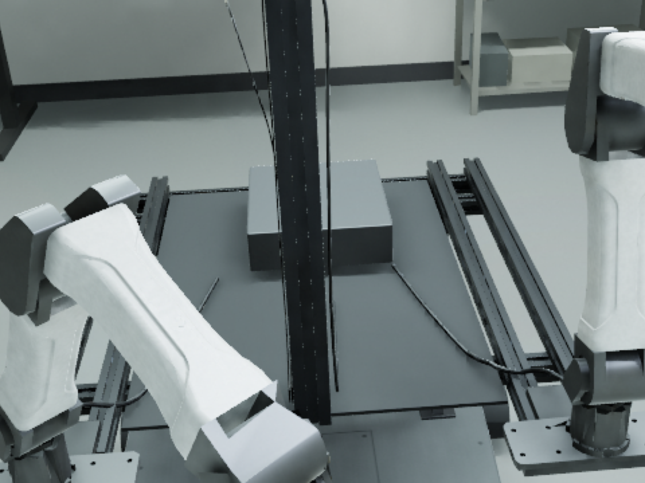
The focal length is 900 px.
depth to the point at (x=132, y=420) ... 1.131 meters
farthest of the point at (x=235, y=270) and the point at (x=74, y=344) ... the point at (x=235, y=270)
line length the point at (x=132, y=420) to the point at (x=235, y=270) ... 0.375 meters
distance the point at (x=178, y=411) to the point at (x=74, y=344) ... 0.240 meters
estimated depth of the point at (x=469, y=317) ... 1.299 meters
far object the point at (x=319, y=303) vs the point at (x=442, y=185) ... the point at (x=442, y=185)
